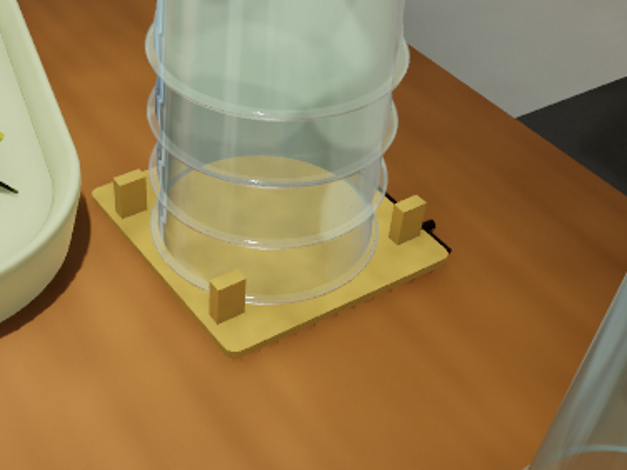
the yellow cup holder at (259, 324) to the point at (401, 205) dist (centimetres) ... 8
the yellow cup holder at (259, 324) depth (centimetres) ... 35
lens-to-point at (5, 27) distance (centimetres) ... 45
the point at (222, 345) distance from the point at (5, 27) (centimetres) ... 22
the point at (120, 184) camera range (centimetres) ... 37
